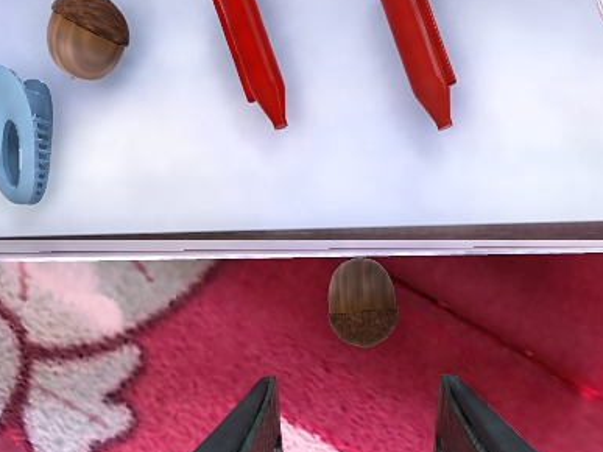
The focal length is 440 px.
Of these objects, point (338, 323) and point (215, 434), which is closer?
point (215, 434)

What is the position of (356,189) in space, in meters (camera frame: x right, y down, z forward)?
(0.016, -0.010, 0.122)

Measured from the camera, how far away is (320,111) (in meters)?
0.125

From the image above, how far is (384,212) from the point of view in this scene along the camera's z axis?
0.120m

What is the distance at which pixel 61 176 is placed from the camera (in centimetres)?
14.3

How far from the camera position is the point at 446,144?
11.7 cm

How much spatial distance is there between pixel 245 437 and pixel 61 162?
107 millimetres

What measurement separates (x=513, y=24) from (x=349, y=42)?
0.044 metres

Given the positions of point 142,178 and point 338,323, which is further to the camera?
point 142,178

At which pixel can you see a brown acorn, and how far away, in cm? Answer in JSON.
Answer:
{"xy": [356, 317], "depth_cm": 10.5}

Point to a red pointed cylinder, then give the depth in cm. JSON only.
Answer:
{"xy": [232, 7], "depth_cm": 12.2}

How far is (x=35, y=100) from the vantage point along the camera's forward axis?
0.138m

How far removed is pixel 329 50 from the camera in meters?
0.125

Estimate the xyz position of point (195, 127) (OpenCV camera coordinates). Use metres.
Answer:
(-0.029, -0.028, 0.134)

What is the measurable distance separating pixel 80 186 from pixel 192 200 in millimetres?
35

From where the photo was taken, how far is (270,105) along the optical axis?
0.120 meters

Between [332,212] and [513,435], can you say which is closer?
[513,435]

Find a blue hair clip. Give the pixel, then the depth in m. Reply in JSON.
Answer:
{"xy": [11, 142], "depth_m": 0.143}

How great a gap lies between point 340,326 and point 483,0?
0.094 m

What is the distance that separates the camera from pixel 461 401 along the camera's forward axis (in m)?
0.081
